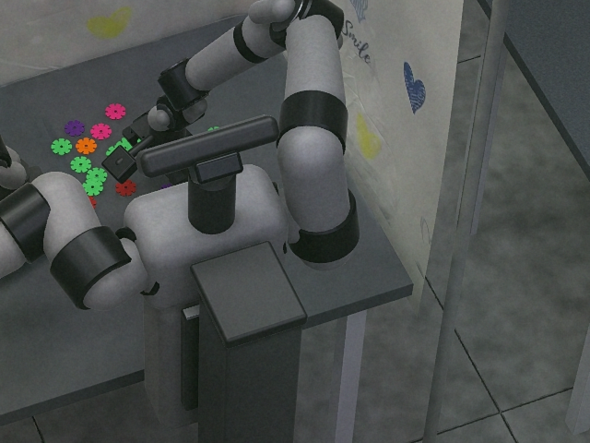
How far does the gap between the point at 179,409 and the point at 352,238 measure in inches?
14.41

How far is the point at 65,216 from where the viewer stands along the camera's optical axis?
285.2cm

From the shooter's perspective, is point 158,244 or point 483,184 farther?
point 483,184

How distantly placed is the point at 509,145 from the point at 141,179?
48.45 inches

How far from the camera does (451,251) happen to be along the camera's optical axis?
14.355 feet

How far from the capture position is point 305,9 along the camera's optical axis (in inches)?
117.62

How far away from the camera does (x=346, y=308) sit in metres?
3.392

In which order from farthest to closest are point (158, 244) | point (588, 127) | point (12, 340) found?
point (588, 127)
point (12, 340)
point (158, 244)

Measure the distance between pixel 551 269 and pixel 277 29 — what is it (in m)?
1.481

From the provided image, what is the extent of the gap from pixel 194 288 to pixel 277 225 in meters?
0.135

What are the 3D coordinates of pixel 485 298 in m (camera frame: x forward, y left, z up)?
(4.311, -0.363, -0.147)

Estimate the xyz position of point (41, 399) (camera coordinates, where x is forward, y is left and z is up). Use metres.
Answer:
(3.262, 0.365, -0.256)

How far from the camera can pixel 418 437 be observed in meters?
4.117

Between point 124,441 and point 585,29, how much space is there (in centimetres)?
112.0

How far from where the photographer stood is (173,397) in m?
3.070

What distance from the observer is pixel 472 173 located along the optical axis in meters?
3.229

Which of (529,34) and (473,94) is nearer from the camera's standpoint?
(529,34)

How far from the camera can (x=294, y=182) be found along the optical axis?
9.285 ft

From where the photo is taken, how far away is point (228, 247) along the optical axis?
2859 mm

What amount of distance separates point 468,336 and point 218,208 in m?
1.530

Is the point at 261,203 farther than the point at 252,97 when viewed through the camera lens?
No

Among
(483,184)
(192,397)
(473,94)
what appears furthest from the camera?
(473,94)

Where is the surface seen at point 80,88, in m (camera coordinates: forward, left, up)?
(3.619, 0.343, 0.213)
